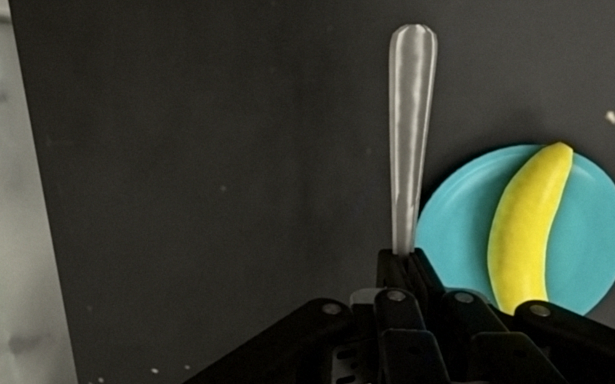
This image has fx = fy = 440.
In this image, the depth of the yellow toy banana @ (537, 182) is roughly 18 centimetres.
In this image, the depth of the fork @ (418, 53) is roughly 15 centimetres.
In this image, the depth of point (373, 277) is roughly 22 centimetres.
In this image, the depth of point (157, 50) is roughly 19 centimetres.
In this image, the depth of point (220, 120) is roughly 20 centimetres.
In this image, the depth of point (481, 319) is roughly 11 centimetres.
